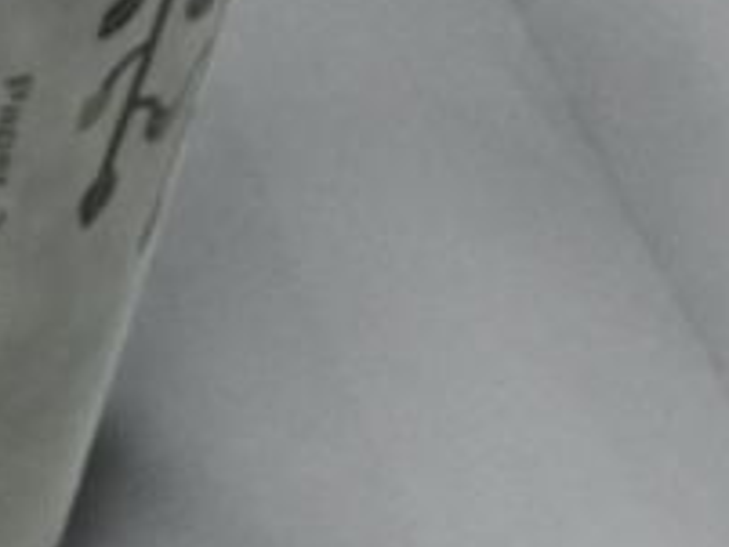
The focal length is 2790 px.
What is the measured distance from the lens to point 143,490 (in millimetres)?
330

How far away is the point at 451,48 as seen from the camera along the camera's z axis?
40.1 centimetres

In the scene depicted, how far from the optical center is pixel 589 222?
0.379m

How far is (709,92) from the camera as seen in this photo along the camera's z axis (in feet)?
1.170

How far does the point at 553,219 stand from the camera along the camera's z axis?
37.8cm

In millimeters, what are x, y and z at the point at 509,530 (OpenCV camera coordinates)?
(18, 31, 336)

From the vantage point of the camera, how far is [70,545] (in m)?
0.322

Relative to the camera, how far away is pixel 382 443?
13.49 inches

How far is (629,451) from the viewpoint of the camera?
349 mm

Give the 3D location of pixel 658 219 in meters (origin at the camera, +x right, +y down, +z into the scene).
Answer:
(0.039, -0.007, 0.374)

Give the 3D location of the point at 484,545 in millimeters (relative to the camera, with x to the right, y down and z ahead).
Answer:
(14, 33, 334)

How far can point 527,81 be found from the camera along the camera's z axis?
0.399 metres
